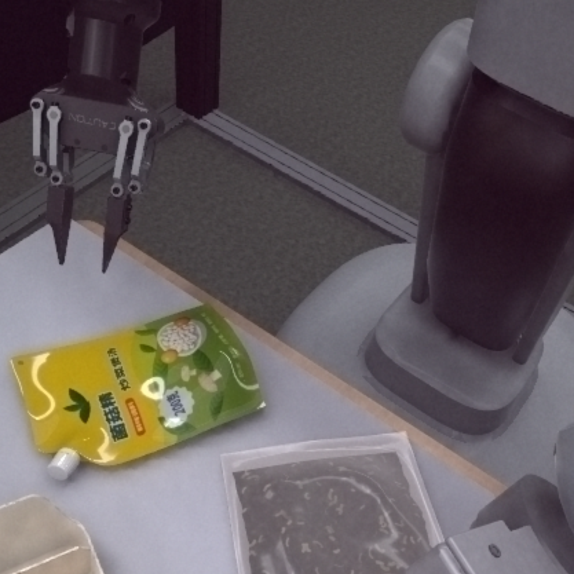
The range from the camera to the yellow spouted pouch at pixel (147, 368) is 0.71 m.
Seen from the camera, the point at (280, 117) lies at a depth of 2.06 m.
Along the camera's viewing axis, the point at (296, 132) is 2.02 m out.
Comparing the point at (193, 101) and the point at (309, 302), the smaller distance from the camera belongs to the point at (309, 302).
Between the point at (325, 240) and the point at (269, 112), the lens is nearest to the point at (325, 240).
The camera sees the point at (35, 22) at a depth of 1.85 m.
